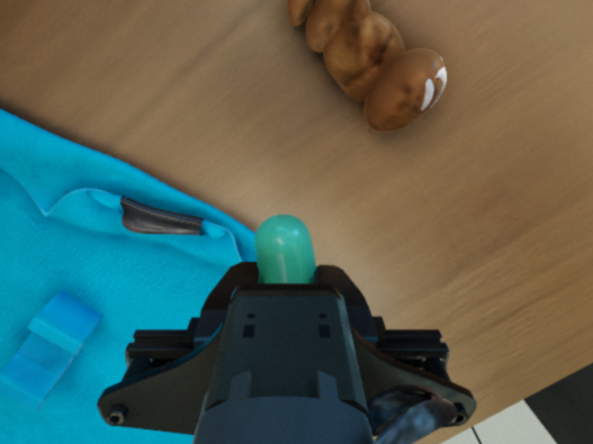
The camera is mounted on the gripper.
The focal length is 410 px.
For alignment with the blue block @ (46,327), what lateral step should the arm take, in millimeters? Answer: left by 131
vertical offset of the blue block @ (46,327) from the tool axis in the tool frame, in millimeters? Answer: down by 51
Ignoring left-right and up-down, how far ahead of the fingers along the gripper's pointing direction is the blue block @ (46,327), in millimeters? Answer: 37
